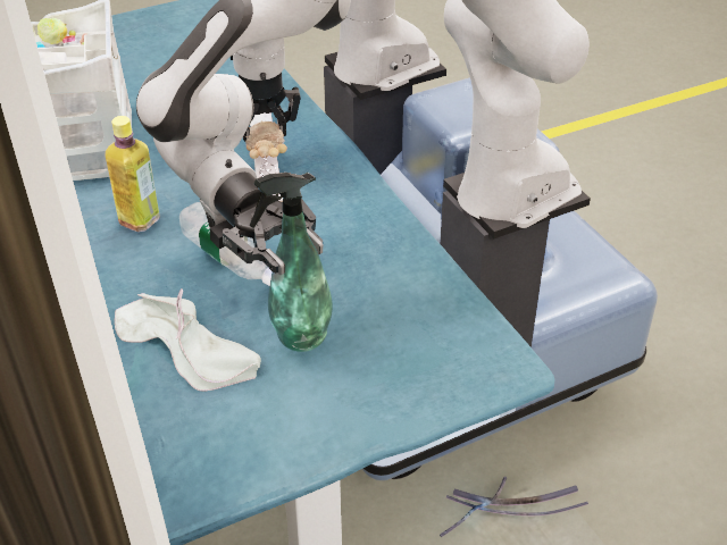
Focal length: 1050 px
Q: Which one is closer up, the off-white cloth seen at <176, 326> or the yellow lumpy toy seen at <51, 34>? Use a full sentence.
A: Of the off-white cloth seen at <176, 326> and the yellow lumpy toy seen at <51, 34>, the camera is closer to the off-white cloth.
Q: Not the pixel distance, the real one: how far is the yellow lumpy toy seen at <51, 34> from the green spray bottle seen at <304, 290>? No need to be exact. Use a full sentence.
A: The green spray bottle seen at <304, 290> lies at a distance from the yellow lumpy toy seen at <51, 34> of about 0.8 m.
Q: what depth is the beige plush keychain seen at <267, 137> at
No need to be exact. Use a full sentence.
A: From the viewpoint of this photo, the beige plush keychain seen at <267, 137> is 1.9 m away.
Q: How far away does the green spray bottle seen at <304, 290> sit from the point where this was shot? No need to be exact. Use a full sentence.
A: The green spray bottle seen at <304, 290> sits 1.5 m from the camera.
Q: What's the 3D distance the spot at <275, 402> to the off-white cloth seen at <176, 326>? No need to be exact. Use a full sentence.
A: The off-white cloth seen at <176, 326> lies at a distance from the spot at <275, 402> of about 0.2 m.
Q: Let me know the depth of the spot at <349, 76>. No need to be exact. Use a full sentence.
A: The z-distance from the camera to the spot at <349, 76> is 2.2 m.
